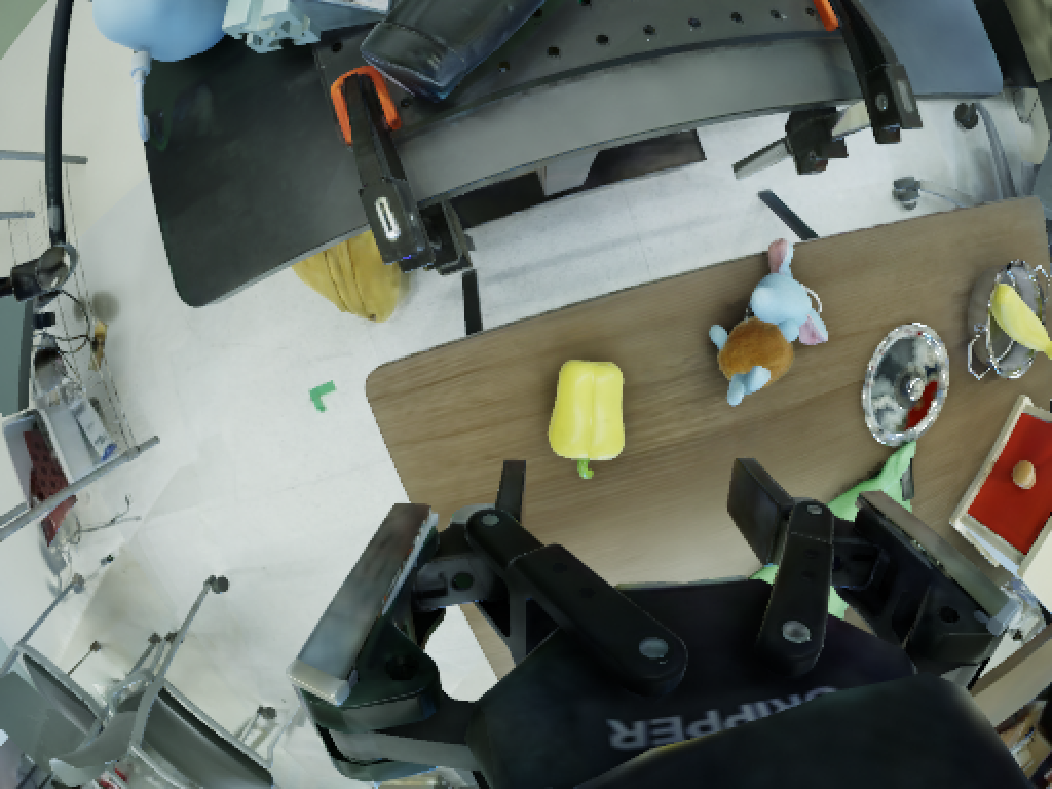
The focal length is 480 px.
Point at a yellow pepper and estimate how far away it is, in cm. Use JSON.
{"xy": [590, 420], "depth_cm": 27.0}
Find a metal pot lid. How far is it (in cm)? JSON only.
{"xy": [894, 401], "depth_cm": 29.5}
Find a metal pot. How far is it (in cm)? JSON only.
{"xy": [1020, 360], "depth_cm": 26.2}
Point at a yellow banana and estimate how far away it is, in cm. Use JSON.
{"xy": [1005, 305], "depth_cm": 23.6}
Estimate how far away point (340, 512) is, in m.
1.14
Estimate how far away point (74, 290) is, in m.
1.01
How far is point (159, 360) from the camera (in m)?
1.05
